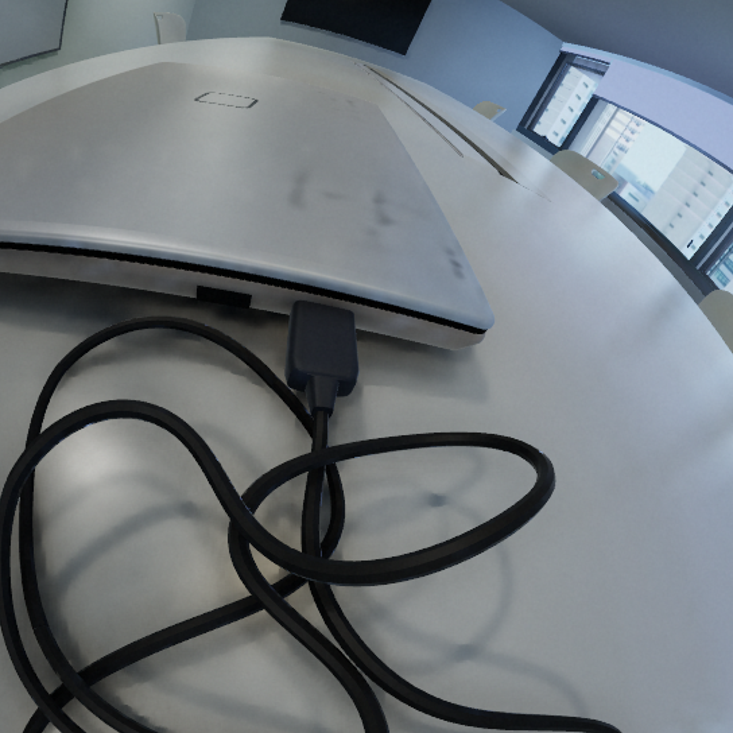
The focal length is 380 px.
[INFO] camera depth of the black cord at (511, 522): 38 mm
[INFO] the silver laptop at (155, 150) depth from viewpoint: 101 mm
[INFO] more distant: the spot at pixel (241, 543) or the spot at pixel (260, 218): the spot at pixel (260, 218)
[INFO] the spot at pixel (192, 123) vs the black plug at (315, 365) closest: the black plug at (315, 365)
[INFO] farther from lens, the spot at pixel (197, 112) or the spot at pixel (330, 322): the spot at pixel (197, 112)
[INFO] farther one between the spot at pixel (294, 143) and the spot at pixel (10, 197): the spot at pixel (294, 143)
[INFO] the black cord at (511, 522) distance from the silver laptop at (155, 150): 141 mm
